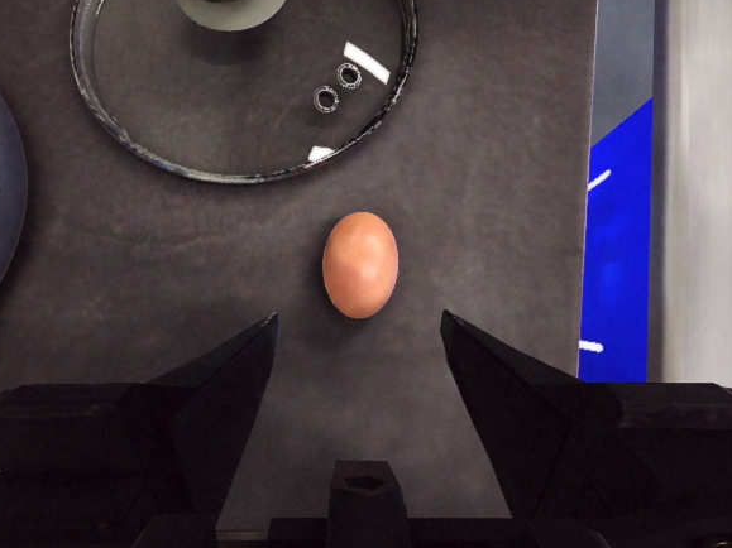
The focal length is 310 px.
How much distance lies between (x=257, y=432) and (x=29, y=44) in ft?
1.02

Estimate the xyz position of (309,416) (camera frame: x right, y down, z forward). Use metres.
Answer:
(-0.034, 0.083, 0.178)

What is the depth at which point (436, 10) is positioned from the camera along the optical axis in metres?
0.23

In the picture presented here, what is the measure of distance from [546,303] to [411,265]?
0.287 feet

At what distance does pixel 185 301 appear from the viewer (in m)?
0.18

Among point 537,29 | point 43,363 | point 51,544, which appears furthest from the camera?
point 537,29

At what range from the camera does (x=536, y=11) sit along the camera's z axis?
237 mm

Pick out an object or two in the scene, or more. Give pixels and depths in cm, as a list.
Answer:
- brown egg (352, 269): 15.3 cm

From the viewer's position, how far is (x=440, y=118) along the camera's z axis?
0.22 meters

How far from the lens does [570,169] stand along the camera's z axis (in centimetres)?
21.5

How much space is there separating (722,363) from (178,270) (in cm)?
33.2

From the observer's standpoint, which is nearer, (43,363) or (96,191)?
(43,363)

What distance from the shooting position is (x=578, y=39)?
234mm

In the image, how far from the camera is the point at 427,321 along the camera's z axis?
0.628ft

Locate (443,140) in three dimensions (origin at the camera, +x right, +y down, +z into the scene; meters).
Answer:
(0.052, -0.091, 0.214)

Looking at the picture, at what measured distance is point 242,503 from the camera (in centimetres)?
16.7

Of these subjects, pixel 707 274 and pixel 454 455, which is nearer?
pixel 454 455

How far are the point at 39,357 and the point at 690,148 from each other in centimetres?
43.4
